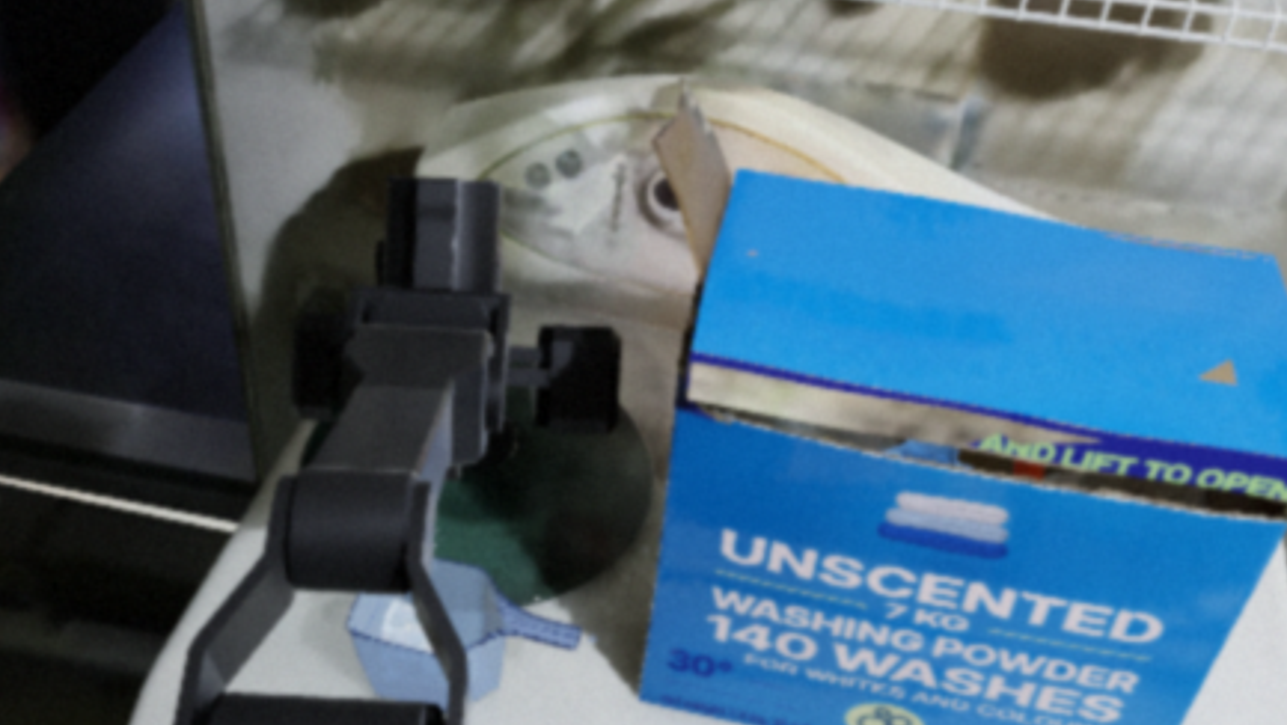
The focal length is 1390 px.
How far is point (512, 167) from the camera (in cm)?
108.9
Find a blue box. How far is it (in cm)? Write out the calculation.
Pixel: (1139, 343)
Edges: (674, 392), (1286, 528)
Apparent size = √((1286 - 674)² + (528 - 392)²) = 627 px
True size ≈ 28.3 cm
Depth = focal length · true size / apparent size = 1390 · 28.3 / 627 = 62.7 cm
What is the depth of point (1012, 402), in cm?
62.6
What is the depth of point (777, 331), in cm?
64.8
